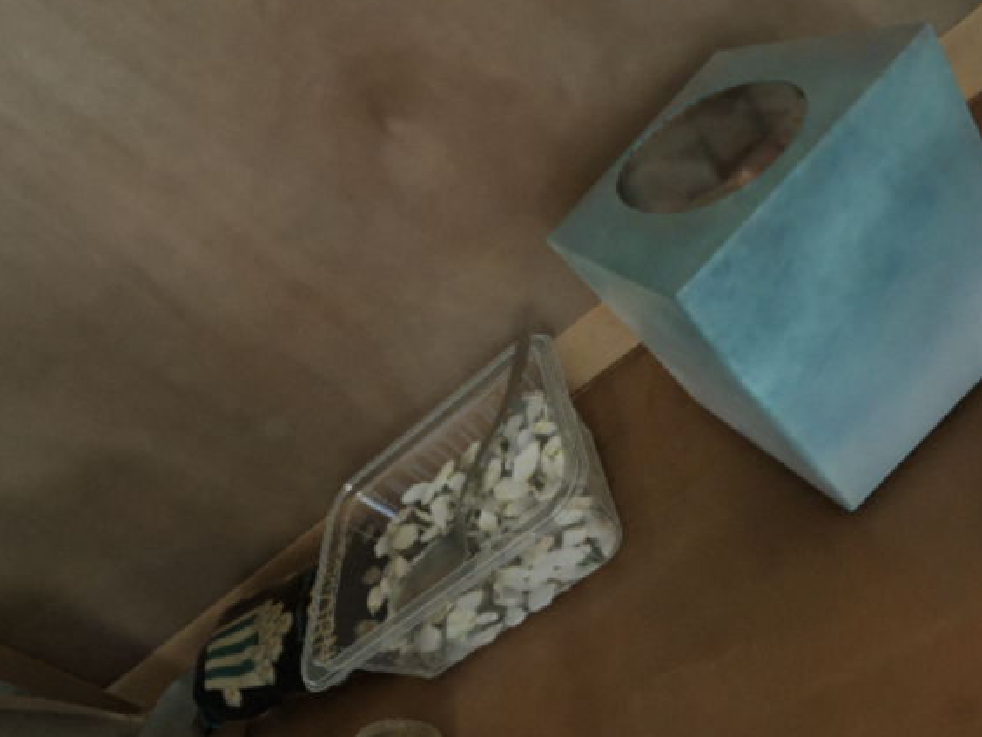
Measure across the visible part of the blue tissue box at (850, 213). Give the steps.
Actual size: about 14.5 cm
Opposite edges: (684, 387), (962, 97)
Size in pixels = sqrt((962 - 684)^2 + (387 - 97)^2) = 402 px
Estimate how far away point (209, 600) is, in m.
0.519
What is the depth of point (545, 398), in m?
0.377
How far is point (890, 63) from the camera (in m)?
0.192
